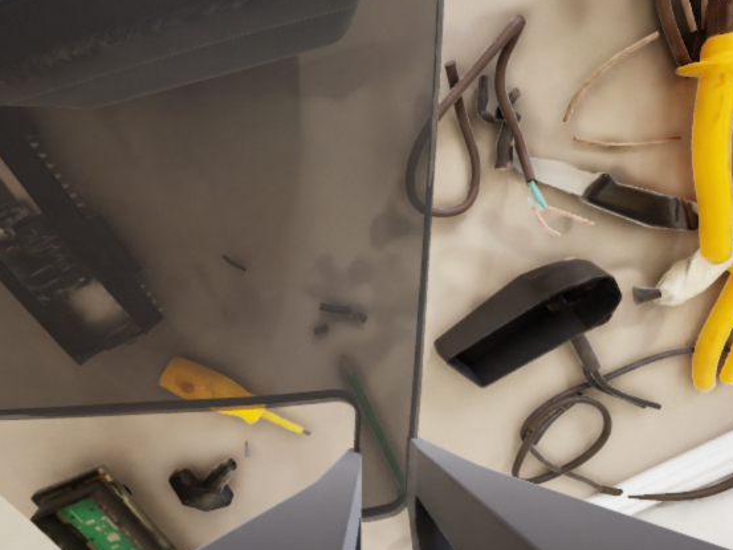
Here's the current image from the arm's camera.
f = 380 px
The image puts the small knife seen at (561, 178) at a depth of 10.0 inches.
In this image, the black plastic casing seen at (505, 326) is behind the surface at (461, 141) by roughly 1.7 inches.
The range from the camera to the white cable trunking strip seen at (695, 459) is 13.6 inches.
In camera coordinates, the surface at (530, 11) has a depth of 9.0 inches.
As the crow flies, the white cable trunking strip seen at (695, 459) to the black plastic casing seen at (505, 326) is 9.2 inches.
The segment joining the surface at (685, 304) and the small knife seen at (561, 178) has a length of 6.2 inches.
